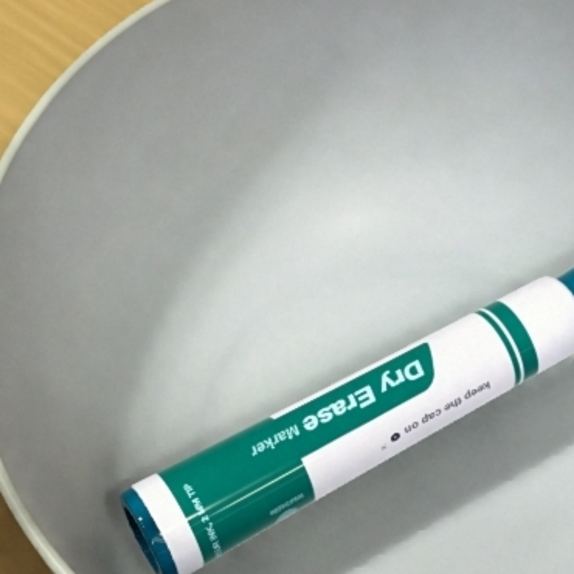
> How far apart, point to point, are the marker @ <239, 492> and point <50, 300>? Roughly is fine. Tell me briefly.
My estimate is 0.05 m.
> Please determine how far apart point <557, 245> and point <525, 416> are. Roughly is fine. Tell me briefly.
Straight line: 0.04 m.
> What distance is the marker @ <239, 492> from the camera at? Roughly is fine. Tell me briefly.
I'd say 0.29 m.
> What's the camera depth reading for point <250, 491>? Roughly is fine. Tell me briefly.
Point <250, 491> sits about 0.29 m away.
